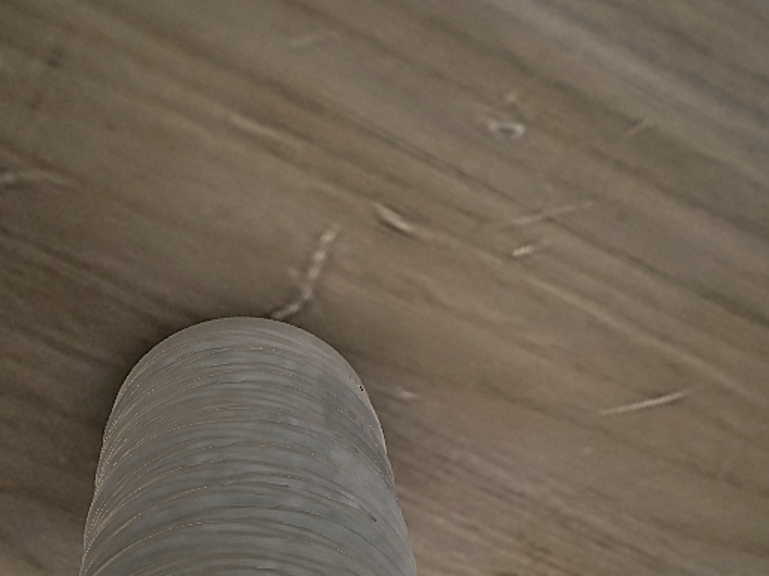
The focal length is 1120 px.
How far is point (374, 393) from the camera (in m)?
0.220
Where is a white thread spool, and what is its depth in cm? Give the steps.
Location: (253, 512)
Opposite edges: (79, 575), (416, 575)
Span in the image = 416 - 79 = 337 px
Physical span ≈ 4.7 cm
Distance from the camera = focal length × physical span / span in the image = 1120 × 4.7 / 337 = 15.6 cm
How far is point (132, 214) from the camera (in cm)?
20.3
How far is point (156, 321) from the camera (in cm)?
21.3
